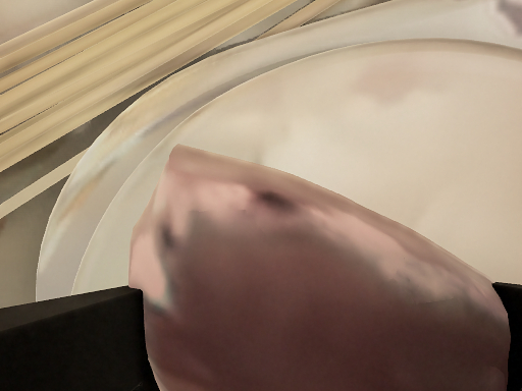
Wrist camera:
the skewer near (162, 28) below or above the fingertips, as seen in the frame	above
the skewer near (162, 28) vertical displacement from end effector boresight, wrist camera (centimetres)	up: 4.0
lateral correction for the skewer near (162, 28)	left
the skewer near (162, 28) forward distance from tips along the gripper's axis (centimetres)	7.0
